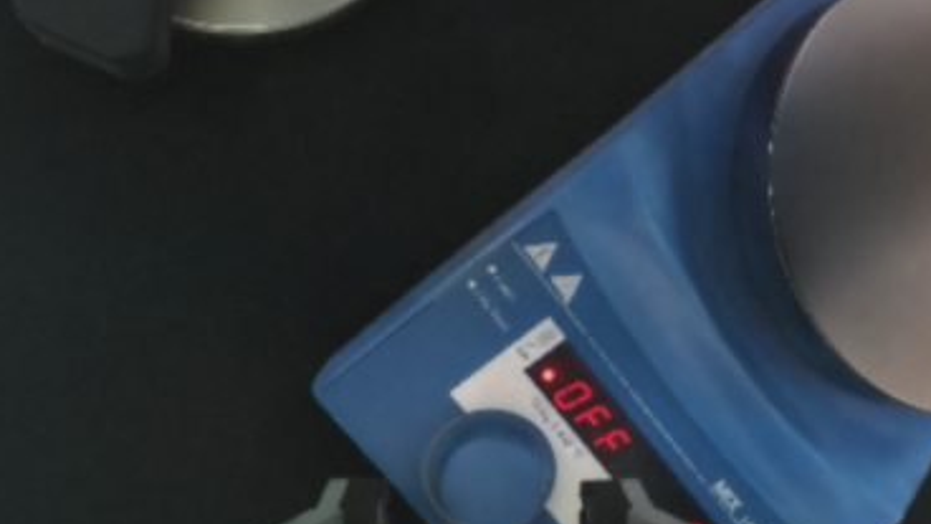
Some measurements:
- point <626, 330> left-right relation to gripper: right
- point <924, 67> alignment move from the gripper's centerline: right by 5.3 in, then up by 4.6 in
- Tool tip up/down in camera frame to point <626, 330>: up
